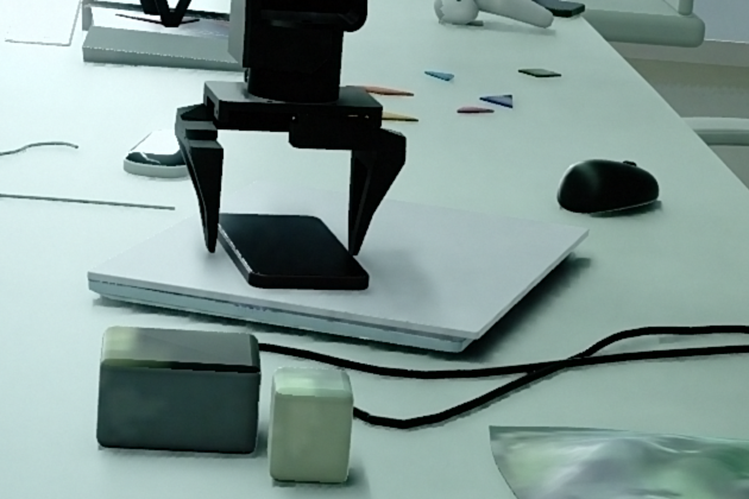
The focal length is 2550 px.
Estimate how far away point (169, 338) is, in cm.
131.2
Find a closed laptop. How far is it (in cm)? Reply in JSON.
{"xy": [428, 297], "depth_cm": 155.4}
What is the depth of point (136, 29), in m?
2.36
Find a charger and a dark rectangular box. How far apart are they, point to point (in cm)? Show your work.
Charger: pixel (327, 405), depth ≈ 124.4 cm
Dark rectangular box: pixel (188, 399), depth ≈ 127.4 cm
Difference across the image ≈ 7.3 cm
Depth difference = 127.4 − 124.4 = 3.0 cm
Total distance = √(difference across the image² + depth difference²) = √(7.3² + 3.0²) = 7.9 cm
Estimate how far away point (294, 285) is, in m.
1.54
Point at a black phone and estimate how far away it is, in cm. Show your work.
Pixel: (282, 256)
Edges: (224, 250), (350, 253)
Apparent span = √((350 − 224)² + (253 − 250)²) = 126 px
Real span ≈ 7.8 cm
Depth = focal length × real span ÷ apparent span = 2550 × 7.8 ÷ 126 = 157.9 cm
